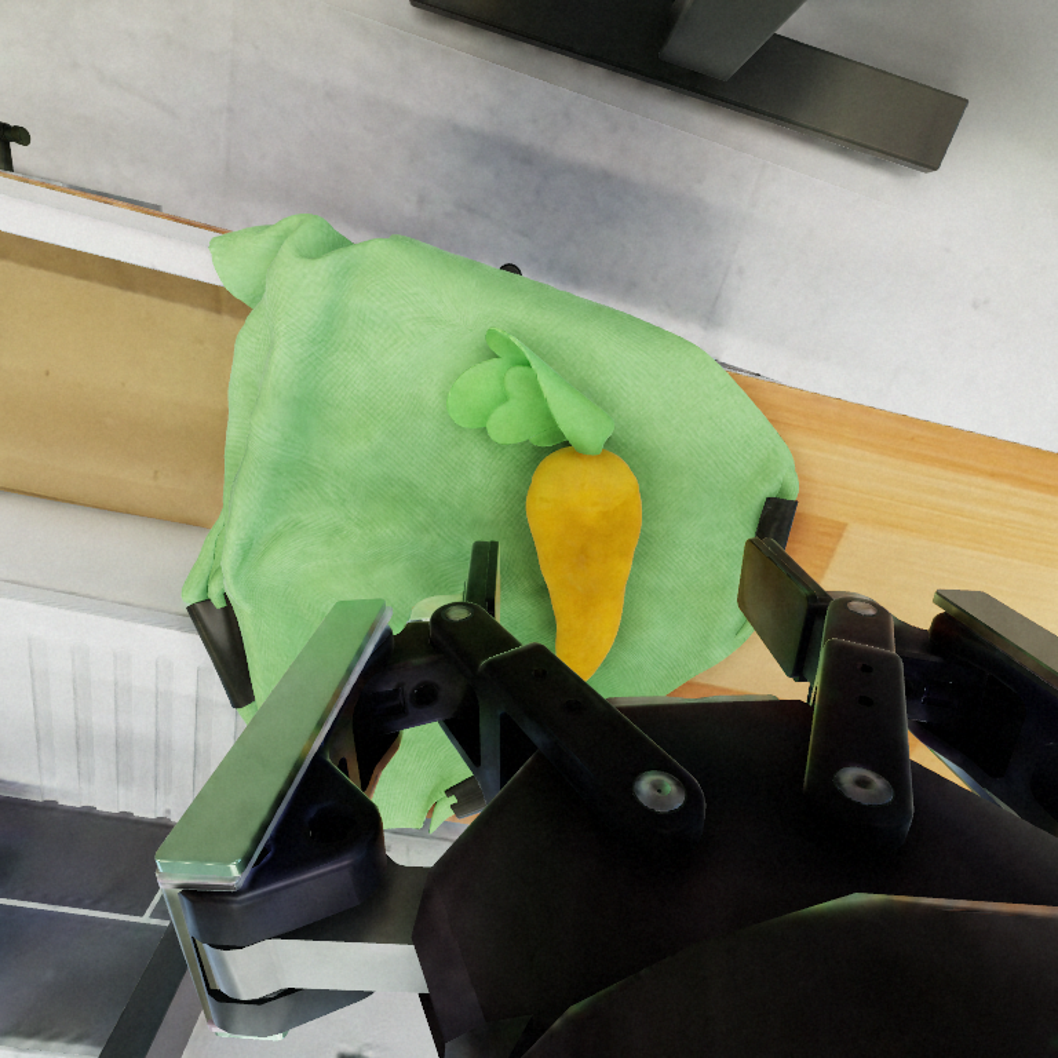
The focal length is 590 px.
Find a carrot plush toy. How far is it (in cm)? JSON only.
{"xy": [590, 488], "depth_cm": 19.8}
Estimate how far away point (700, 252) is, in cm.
72.7
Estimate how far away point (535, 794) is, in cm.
7.9
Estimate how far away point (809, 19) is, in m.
0.642
